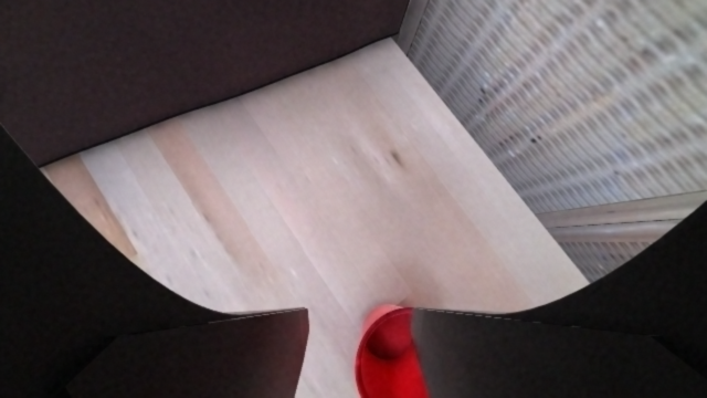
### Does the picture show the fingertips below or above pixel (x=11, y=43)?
In the picture, the fingertips are below pixel (x=11, y=43).

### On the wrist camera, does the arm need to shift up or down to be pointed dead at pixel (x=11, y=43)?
It has to go up to point at pixel (x=11, y=43).

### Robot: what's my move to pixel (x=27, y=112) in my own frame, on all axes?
Pixel (x=27, y=112) is 25.4 cm left, 7.3 cm up and 13.1 cm forward.

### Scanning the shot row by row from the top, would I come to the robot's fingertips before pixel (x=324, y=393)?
Yep.

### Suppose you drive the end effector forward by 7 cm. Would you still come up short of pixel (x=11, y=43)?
Yep.

